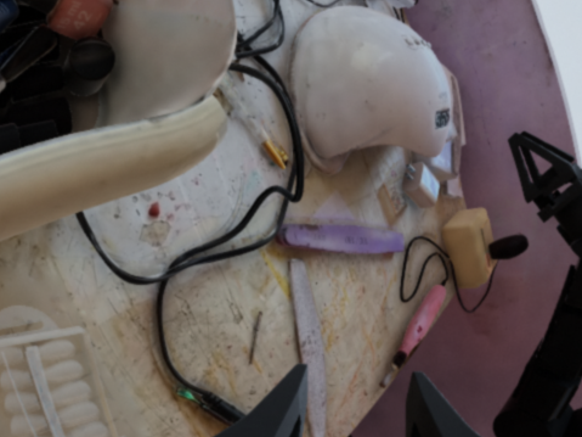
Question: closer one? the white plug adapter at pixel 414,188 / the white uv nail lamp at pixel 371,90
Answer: The white uv nail lamp.

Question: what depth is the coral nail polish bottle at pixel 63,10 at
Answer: Approximately 16.7cm.

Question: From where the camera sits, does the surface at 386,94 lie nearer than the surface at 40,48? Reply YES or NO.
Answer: NO.

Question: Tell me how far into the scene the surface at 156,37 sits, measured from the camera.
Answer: Approximately 17.0cm.

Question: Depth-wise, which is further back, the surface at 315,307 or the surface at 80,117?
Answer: The surface at 315,307.

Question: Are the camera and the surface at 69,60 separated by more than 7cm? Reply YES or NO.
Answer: YES.

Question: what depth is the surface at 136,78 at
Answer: Approximately 18.8cm.

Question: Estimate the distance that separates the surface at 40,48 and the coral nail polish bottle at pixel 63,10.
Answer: Approximately 2.4cm.

